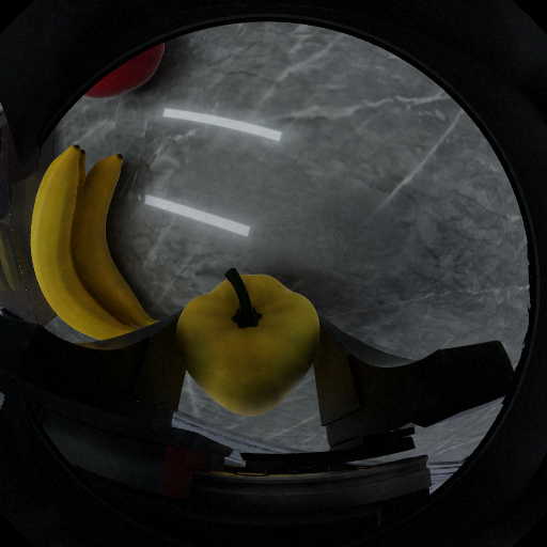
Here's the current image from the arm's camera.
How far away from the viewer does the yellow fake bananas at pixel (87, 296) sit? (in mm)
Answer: Depth: 160 mm.
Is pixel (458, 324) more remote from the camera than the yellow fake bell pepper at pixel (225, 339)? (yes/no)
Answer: Yes.
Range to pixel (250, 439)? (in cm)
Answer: I'd estimate 28.8 cm.
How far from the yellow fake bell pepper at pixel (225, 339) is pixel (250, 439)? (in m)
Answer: Somewhere around 0.270 m.
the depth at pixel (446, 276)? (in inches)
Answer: Roughly 6.5 in from the viewpoint.
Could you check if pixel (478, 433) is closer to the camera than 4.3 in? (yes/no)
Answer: No.
